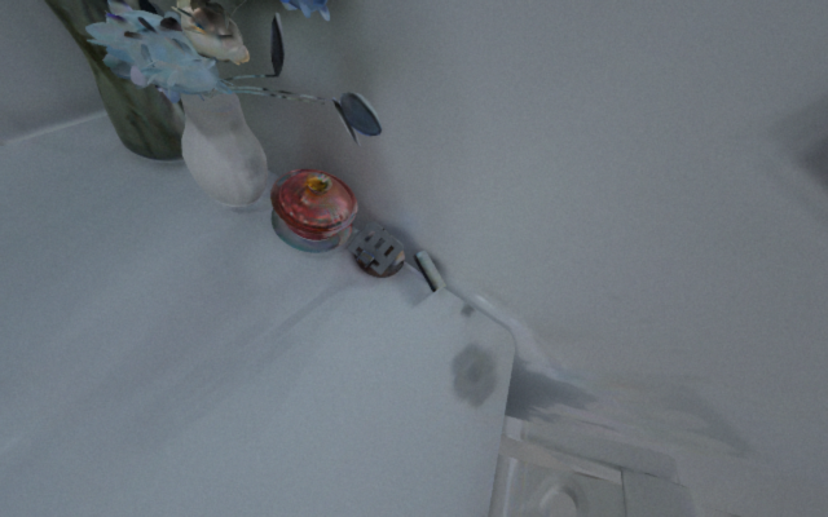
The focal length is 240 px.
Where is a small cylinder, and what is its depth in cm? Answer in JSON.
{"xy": [421, 256], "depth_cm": 47.3}
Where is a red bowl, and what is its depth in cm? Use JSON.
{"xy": [303, 233], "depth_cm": 35.8}
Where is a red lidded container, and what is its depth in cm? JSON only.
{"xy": [307, 207], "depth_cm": 33.1}
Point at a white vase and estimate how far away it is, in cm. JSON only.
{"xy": [214, 129], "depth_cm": 27.1}
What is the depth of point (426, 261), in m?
0.472
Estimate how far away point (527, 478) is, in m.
0.393
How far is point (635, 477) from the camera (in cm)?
30.8
